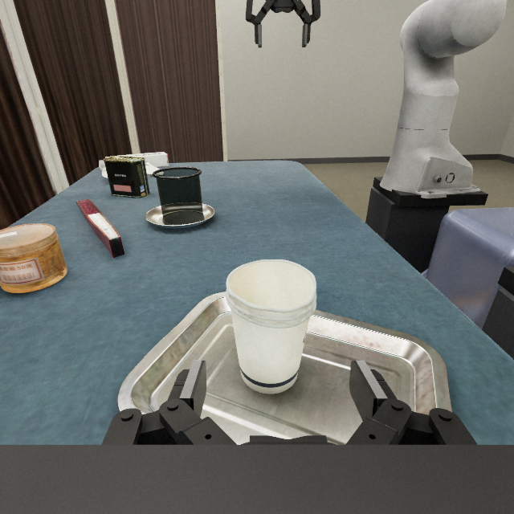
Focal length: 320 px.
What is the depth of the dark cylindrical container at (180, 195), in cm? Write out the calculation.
Actual size ≈ 8.0 cm
Edges: (159, 197), (201, 194)
Apparent size = sqrt((201 - 159)^2 + (197 - 194)^2) = 42 px
Depth = focal length * actual size / apparent size = 320 * 8.0 / 42 = 61.0 cm
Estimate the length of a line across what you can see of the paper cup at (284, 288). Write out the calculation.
Actual size ≈ 7.1 cm
Edges: (226, 288), (316, 288)
Apparent size = 316 - 226 = 90 px
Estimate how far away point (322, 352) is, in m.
0.327
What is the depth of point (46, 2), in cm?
102.4
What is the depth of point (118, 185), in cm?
79.6
